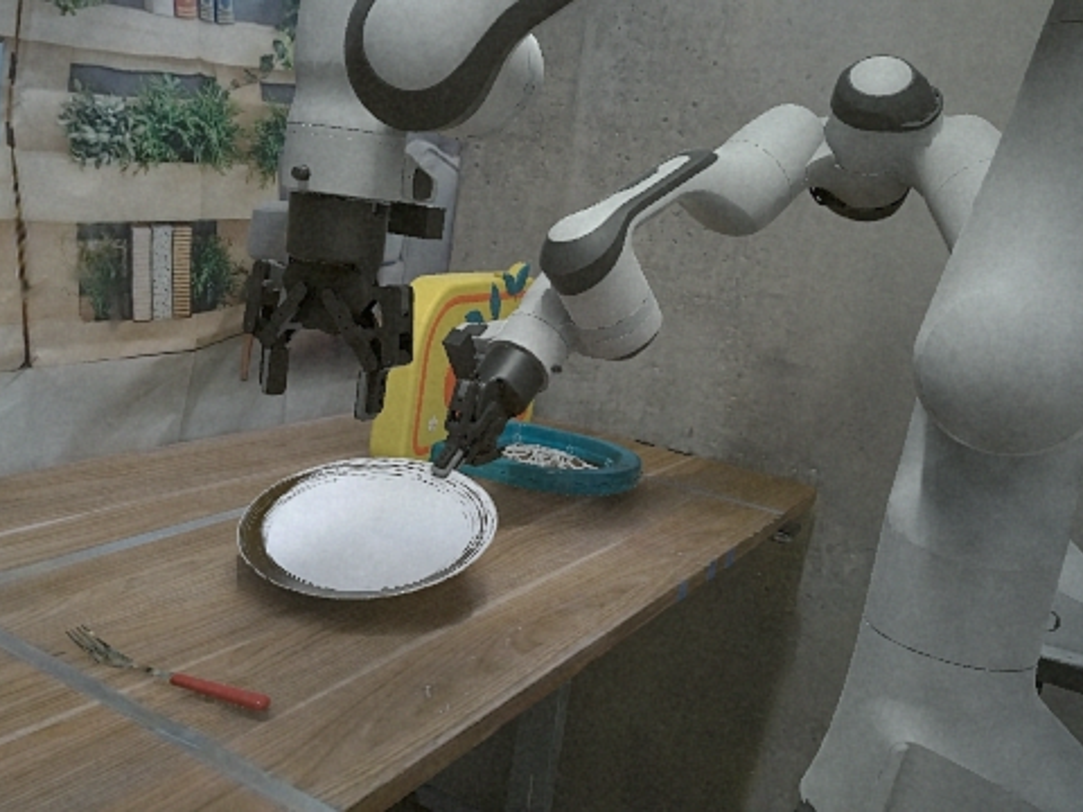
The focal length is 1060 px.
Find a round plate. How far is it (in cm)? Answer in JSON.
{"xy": [389, 524], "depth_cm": 109.7}
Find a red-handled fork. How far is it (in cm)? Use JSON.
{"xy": [116, 657], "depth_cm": 86.5}
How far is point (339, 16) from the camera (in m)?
0.727
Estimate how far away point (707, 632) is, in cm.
188.3
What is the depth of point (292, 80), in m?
1.511
